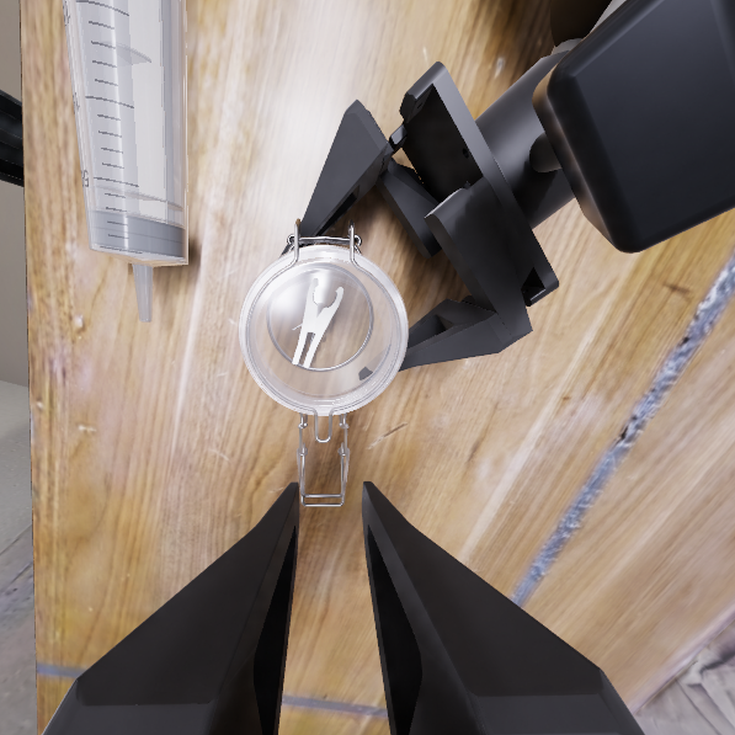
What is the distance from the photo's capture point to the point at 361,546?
0.902 feet

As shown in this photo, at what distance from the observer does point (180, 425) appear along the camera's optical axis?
0.704ft

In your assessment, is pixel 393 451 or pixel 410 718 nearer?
pixel 410 718

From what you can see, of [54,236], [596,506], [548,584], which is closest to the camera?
[54,236]

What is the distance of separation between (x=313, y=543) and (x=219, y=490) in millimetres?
102

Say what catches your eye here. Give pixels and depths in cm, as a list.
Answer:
- clear syringe (121, 75): 12.5 cm
- clear jar (294, 323): 12.5 cm

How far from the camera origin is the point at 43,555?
0.222 m

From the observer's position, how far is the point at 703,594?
36.3 cm

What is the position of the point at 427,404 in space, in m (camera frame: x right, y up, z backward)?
(0.042, -0.033, -0.246)

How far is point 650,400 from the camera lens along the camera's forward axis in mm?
279

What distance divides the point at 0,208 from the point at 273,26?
1.299 metres

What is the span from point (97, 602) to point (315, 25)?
490 mm

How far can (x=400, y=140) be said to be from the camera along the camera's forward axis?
0.537ft

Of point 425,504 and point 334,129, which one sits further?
point 425,504

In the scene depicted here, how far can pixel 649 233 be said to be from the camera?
73 millimetres

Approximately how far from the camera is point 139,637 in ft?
0.117

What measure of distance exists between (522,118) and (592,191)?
8.5 cm

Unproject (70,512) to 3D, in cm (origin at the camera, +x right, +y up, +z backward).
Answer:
(-26.4, -12.9, -21.7)
